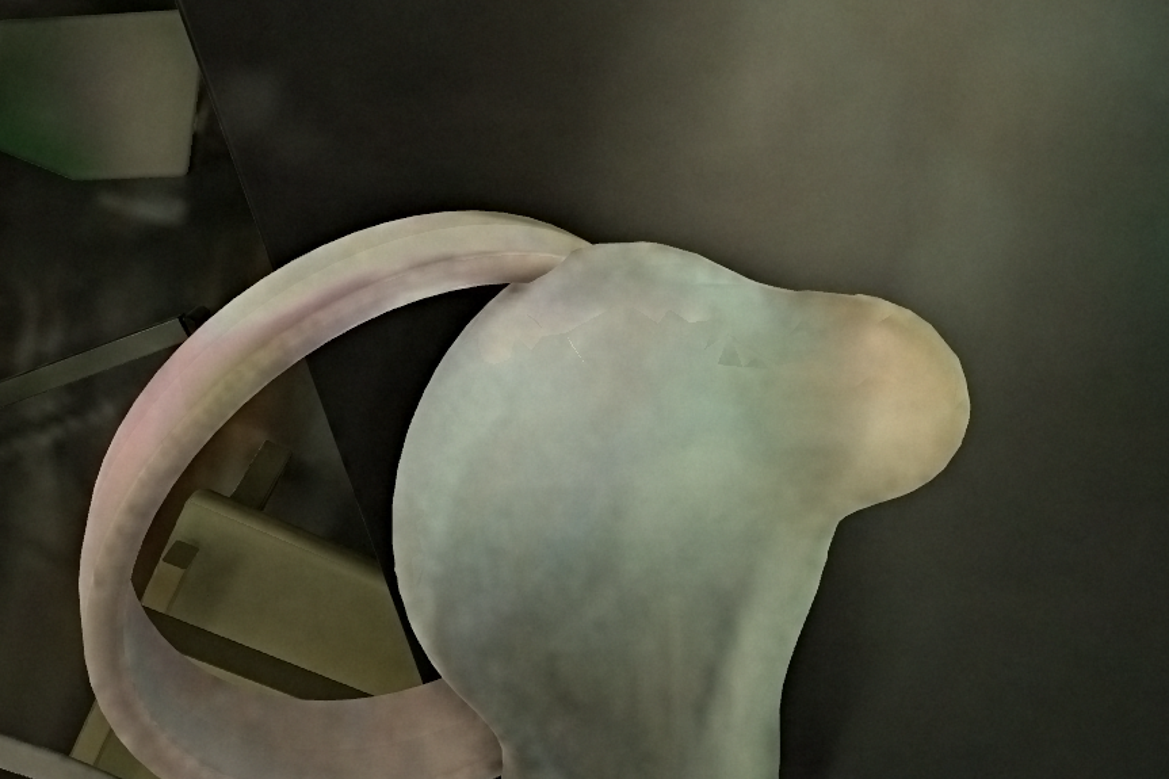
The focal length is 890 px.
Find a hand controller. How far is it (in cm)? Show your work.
Location: (646, 674)
Endpoints: (104, 458), (812, 601)
Apparent size = sqrt((812 - 104)^2 + (601 - 458)^2) = 722 px
True size ≈ 7.5 cm
Distance from the camera = focal length * true size / apparent size = 890 * 7.5 / 722 = 9.2 cm
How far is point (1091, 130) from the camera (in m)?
0.122
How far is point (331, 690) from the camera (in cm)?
67.4
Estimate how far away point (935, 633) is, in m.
0.148
